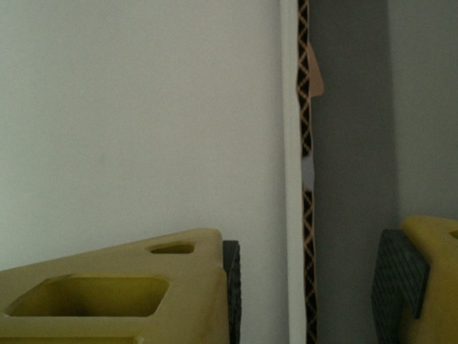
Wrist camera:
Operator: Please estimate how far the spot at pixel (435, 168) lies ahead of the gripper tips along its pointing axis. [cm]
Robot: Around 3.7 cm forward.
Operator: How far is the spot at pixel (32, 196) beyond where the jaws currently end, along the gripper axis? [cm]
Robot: Still 3.5 cm.
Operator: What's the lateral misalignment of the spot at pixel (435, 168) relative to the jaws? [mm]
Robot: About 27 mm to the right, I think.
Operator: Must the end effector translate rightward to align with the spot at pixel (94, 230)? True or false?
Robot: false
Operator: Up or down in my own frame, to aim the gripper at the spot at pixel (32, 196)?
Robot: You'd move down.
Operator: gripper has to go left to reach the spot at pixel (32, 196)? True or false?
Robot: true
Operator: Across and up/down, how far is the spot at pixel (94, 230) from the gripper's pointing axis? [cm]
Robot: It's 3.8 cm to the left and 1.7 cm down in the gripper's frame.
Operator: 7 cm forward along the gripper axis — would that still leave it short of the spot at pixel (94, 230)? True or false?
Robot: false
